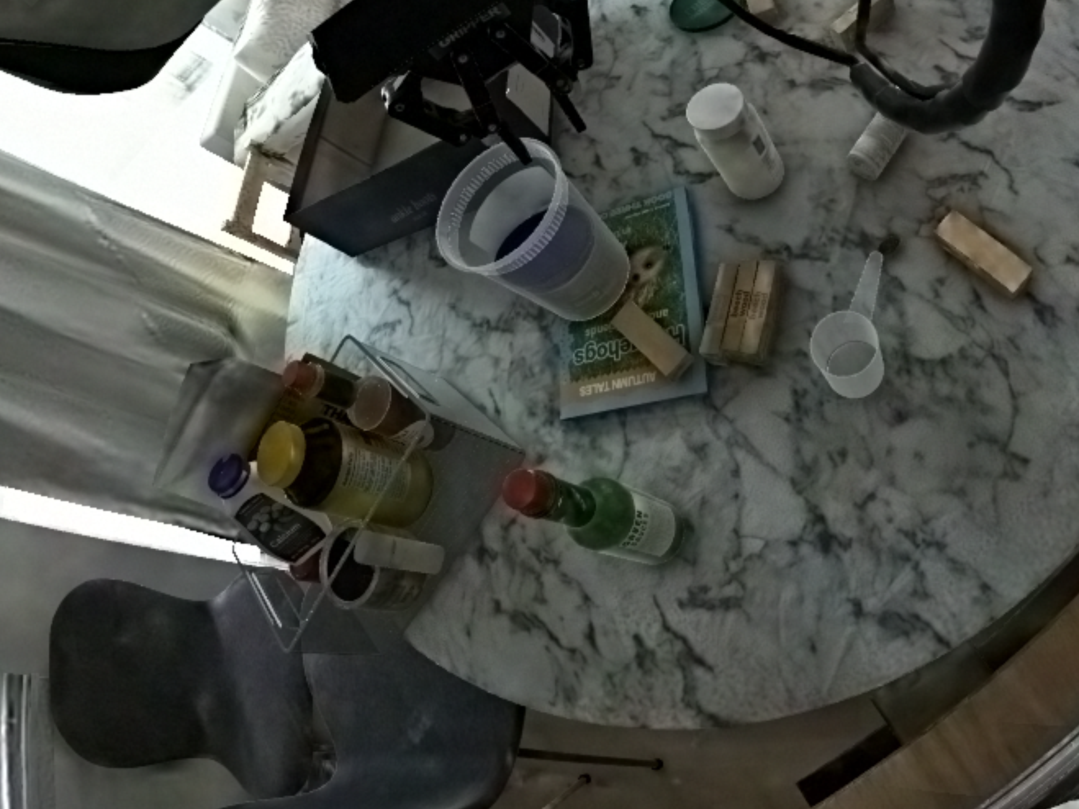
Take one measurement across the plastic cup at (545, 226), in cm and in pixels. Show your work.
Actual span ≈ 16.1 cm
Endpoints: (451, 183), (628, 265)
Apparent span = √((628 − 451)² + (265 − 183)²) = 195 px
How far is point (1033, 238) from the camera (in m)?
0.347
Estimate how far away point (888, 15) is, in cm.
43.9
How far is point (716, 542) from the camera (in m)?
0.462
